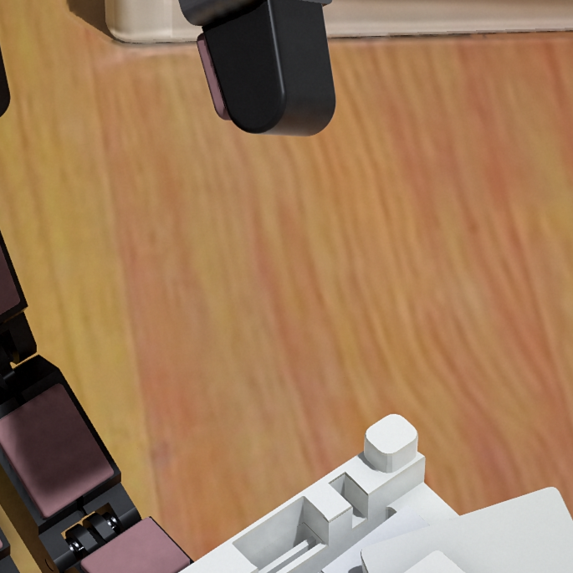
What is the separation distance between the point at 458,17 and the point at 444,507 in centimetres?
30.2

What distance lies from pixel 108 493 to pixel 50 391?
0.03 m

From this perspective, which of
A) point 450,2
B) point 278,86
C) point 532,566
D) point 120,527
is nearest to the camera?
point 278,86

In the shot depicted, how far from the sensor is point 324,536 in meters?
0.68

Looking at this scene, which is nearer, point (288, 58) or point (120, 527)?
point (288, 58)

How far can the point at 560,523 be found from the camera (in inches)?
26.20

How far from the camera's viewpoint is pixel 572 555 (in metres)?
0.66

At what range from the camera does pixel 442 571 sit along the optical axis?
0.64 m

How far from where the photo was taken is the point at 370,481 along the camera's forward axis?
0.68 metres

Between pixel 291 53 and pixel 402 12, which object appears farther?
pixel 402 12

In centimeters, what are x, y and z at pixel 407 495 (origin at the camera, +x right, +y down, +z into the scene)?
(3.3, 5.7, 69.4)

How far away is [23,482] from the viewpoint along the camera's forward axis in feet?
2.25

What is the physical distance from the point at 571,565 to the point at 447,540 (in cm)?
3.3

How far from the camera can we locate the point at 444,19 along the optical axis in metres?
0.95

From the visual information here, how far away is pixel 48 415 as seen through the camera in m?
0.69

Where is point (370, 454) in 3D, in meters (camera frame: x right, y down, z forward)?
(0.023, 0.045, 0.685)

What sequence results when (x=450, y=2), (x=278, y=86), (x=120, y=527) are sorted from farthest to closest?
1. (x=450, y=2)
2. (x=120, y=527)
3. (x=278, y=86)

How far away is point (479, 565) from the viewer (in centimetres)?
66.0

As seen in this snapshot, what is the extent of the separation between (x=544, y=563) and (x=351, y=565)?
52mm

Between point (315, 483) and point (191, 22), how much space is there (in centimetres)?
16.6

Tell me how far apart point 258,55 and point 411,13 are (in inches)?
15.48

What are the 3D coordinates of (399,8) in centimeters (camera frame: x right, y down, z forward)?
(4.2, -10.2, 94.2)

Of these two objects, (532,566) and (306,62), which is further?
(532,566)
